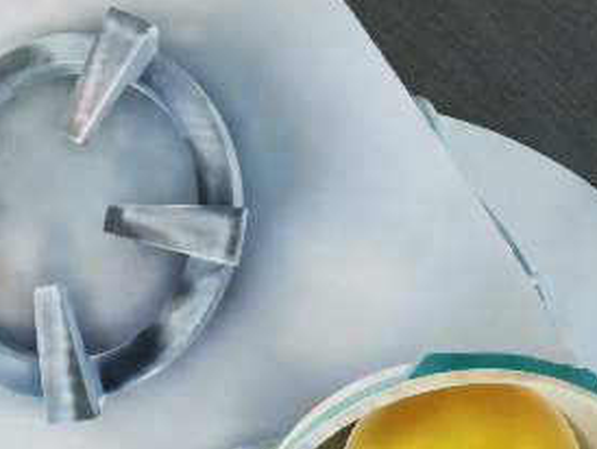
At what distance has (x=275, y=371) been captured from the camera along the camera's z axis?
0.236 m

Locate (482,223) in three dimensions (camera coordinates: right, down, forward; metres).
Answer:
(0.062, -0.001, 0.233)

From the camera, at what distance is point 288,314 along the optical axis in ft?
0.776

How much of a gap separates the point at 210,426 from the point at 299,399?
3.3 cm

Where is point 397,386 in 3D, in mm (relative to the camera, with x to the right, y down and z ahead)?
(21, 35, 148)

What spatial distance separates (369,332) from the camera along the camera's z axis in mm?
234

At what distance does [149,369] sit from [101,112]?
8.6 centimetres

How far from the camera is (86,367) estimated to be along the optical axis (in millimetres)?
221

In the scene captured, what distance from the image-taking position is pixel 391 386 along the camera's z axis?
0.150 meters

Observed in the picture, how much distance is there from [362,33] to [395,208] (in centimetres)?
6.3

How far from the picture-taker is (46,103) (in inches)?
9.80

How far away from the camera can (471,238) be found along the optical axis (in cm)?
23.3

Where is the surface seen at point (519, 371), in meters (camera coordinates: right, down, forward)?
(0.049, 0.032, 0.149)

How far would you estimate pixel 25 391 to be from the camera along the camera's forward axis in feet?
0.759

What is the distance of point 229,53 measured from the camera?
244 millimetres
